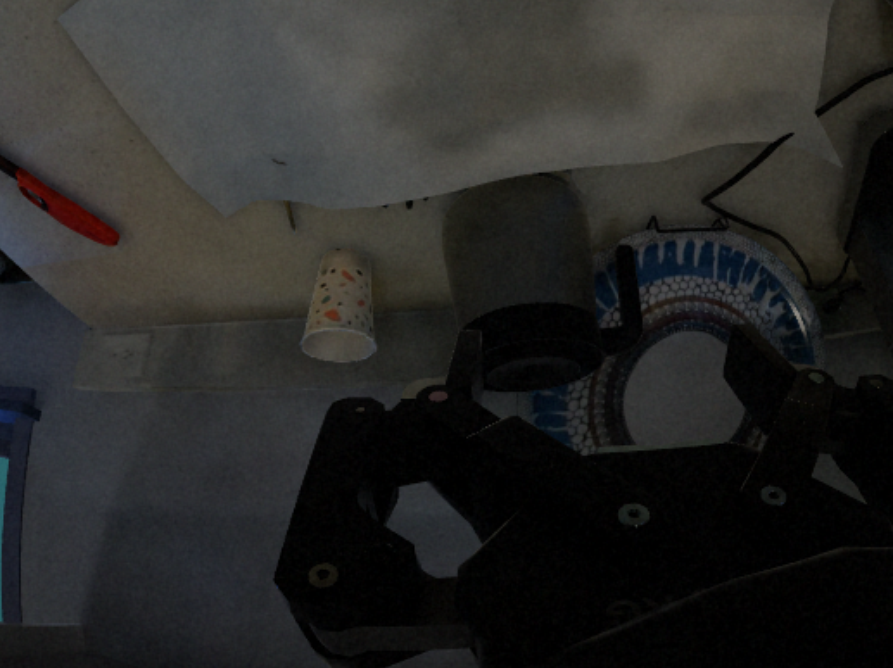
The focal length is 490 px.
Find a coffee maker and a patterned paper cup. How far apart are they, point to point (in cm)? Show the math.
Coffee maker: at (888, 239), depth ≈ 49.4 cm
Patterned paper cup: at (348, 315), depth ≈ 48.1 cm
Offset in the image plane ≈ 65.7 cm
Depth offset = 49.4 - 48.1 = 1.3 cm
Distance = √(offset in the image plane² + depth offset²) = √(65.7² + 1.3²) = 65.7 cm
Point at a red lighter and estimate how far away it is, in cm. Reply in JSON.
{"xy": [69, 209], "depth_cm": 36.5}
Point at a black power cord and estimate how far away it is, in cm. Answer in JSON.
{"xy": [760, 157], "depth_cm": 42.3}
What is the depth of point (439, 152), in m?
0.375
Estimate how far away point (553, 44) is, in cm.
31.5
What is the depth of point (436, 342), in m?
0.659
